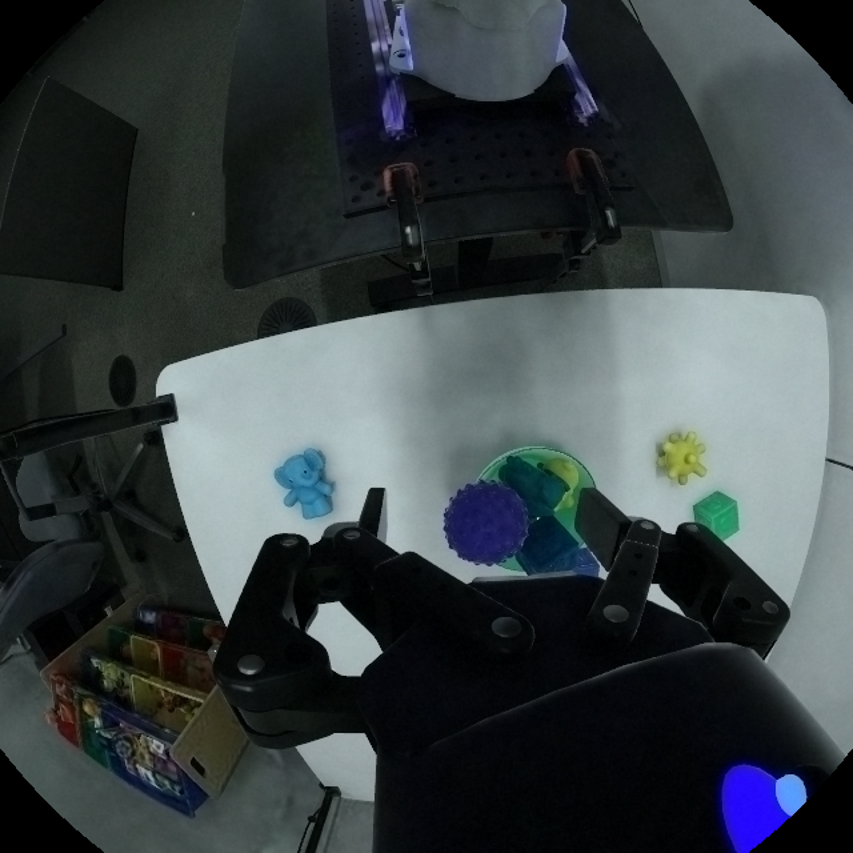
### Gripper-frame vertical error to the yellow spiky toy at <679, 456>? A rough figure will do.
down: 6 centimetres

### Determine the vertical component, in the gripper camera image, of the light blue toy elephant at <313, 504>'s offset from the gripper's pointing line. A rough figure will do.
down: 14 centimetres

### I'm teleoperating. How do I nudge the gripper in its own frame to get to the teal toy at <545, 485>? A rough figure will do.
right: 10 centimetres, down: 7 centimetres and forward: 17 centimetres

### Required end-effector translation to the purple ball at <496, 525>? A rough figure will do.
right: 4 centimetres, down: 9 centimetres and forward: 12 centimetres

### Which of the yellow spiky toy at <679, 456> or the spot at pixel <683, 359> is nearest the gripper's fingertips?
the yellow spiky toy at <679, 456>

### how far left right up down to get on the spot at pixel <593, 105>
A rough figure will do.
right: 15 centimetres and up: 33 centimetres

